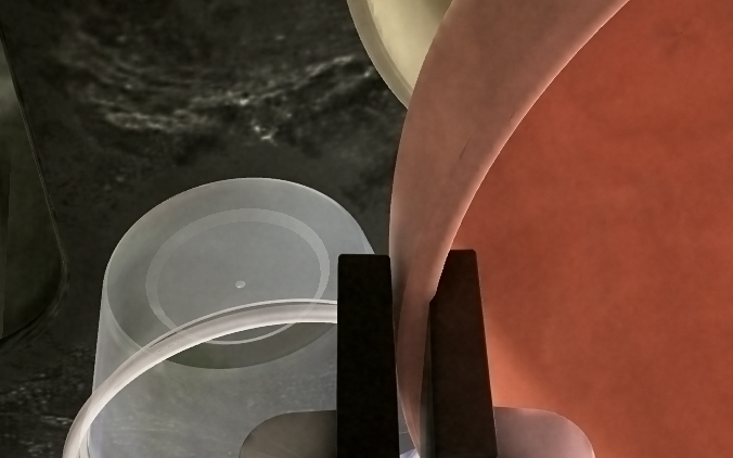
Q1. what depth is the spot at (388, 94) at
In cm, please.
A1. The depth is 32.5 centimetres.

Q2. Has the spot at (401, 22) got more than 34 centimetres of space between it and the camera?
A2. No

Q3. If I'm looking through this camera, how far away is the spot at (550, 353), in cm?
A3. Looks like 21.3 centimetres.

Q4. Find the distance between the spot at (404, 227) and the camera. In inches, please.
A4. Around 5.6 inches.

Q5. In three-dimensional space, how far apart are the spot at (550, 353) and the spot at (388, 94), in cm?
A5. Estimated: 13.3 centimetres.

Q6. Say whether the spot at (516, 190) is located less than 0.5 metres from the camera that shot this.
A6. Yes

